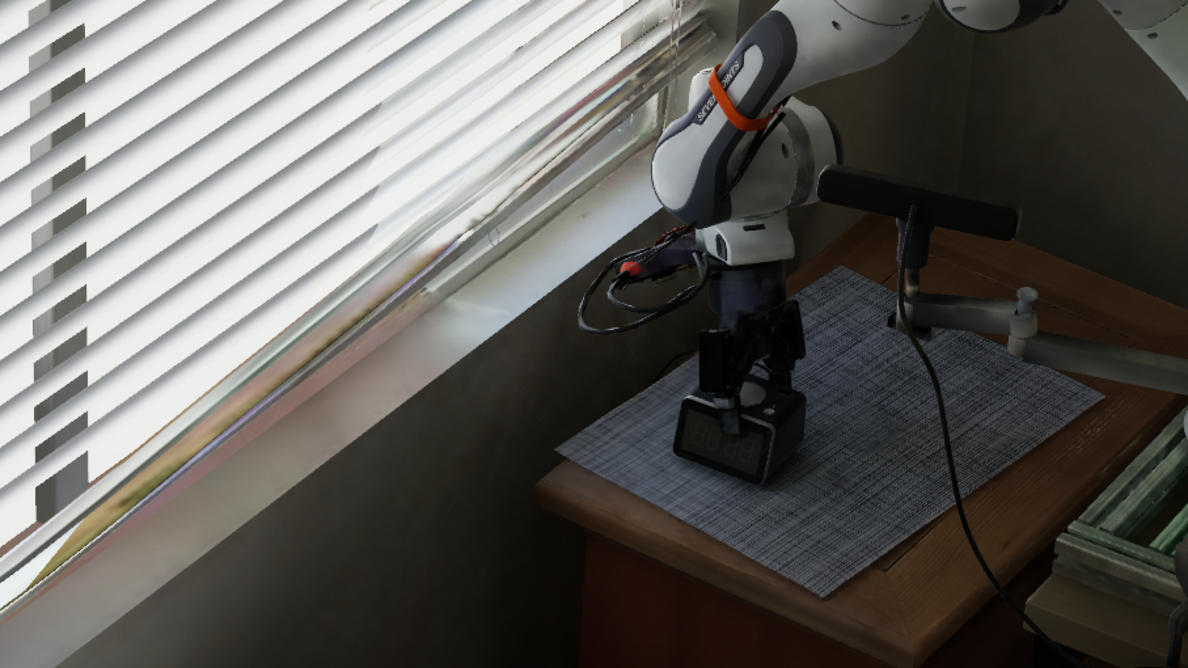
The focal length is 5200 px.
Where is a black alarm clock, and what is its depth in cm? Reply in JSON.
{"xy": [751, 452], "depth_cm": 491.0}
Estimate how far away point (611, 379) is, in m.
5.156
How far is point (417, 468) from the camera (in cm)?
488.4
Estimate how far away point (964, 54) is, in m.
5.578
